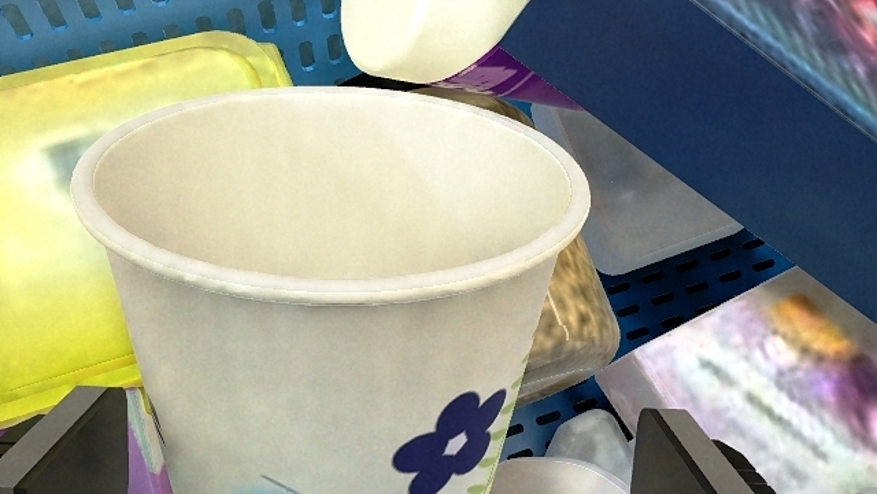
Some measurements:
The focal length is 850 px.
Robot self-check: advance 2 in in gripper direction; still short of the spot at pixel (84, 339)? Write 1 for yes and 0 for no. 0
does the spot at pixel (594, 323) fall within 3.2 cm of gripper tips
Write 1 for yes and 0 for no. 0
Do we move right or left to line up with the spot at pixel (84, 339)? Left.
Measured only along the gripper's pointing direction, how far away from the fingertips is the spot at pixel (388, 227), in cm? About 3.1 cm.
